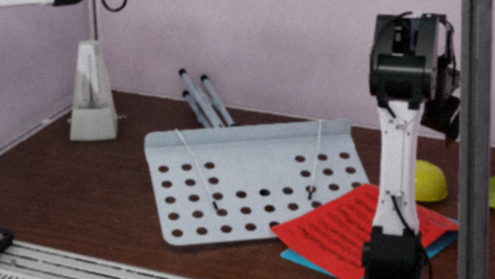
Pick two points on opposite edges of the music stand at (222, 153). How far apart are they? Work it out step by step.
Real size ≈ 39.8 cm
Edges: (147, 160), (353, 142)
Size in pixels = √((353 - 147)² + (160 - 142)²) = 207 px
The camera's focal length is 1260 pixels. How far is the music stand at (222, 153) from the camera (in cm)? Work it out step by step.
Distance = focal length × real size / size in pixels = 1260 × 39.8 / 207 = 242.3 cm
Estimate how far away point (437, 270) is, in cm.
208.0
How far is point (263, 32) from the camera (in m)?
2.732
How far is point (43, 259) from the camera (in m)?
2.166
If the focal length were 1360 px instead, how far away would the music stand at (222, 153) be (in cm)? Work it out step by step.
Distance = focal length × real size / size in pixels = 1360 × 39.8 / 207 = 261.5 cm
